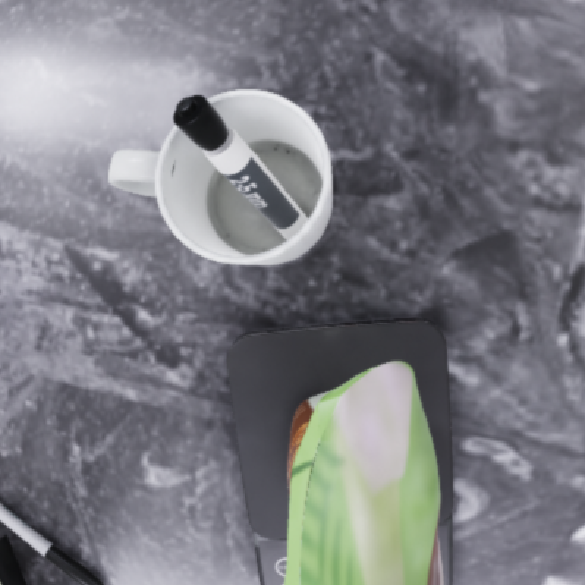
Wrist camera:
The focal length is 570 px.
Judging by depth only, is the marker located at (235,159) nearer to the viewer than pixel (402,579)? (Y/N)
N
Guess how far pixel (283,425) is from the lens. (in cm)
32.4 cm
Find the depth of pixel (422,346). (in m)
0.316 m
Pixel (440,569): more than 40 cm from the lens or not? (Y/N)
N
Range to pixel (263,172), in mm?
282 mm
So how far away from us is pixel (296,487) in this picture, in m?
0.133 m
